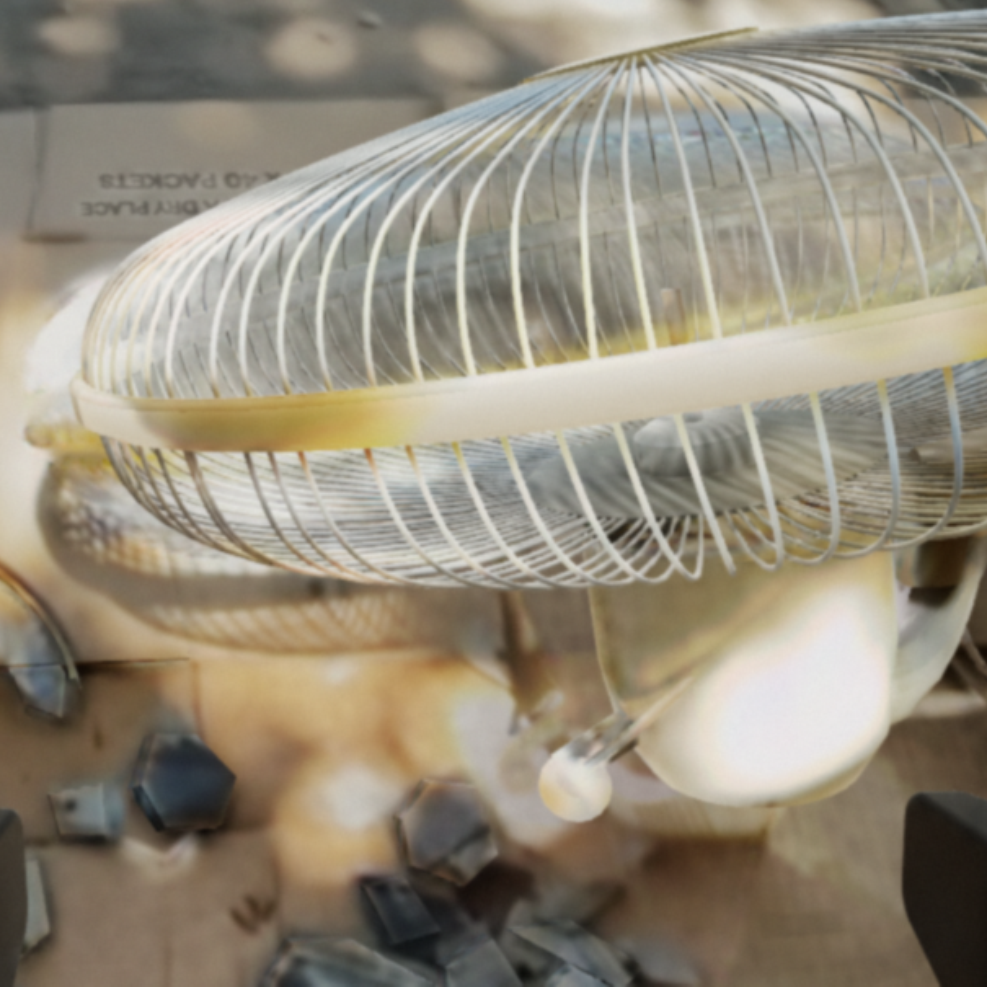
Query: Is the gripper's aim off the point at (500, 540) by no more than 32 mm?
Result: No.
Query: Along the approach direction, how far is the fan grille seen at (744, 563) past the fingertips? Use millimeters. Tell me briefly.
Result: Close to 355 mm.
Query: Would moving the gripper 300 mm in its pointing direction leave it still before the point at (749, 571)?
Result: Yes.
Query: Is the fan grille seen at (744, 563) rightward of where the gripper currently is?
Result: Yes.
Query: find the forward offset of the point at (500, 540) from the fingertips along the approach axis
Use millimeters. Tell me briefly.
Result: About 223 mm along the axis.
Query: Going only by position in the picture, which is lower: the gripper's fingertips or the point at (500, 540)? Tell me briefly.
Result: The gripper's fingertips are lower in the picture.
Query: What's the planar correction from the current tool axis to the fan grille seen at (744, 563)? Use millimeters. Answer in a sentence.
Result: Move the gripper 142 mm right and 85 mm down.
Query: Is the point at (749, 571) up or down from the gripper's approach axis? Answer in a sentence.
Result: In the gripper's frame, pointing straight at the point at (749, 571) requires the gripper to move down.
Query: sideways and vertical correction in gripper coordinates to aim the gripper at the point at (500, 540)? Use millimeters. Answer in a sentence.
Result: To line the gripper up with the point at (500, 540) in its own frame, it should move 34 mm right and 38 mm down.
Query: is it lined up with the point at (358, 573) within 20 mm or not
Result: No.
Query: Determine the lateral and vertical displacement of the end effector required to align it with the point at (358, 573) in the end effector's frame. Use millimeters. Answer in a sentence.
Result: The alignment correction needed for the point at (358, 573) in the gripper frame is 2 mm left and 62 mm down.
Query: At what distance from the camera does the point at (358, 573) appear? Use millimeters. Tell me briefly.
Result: Looks like 379 mm.
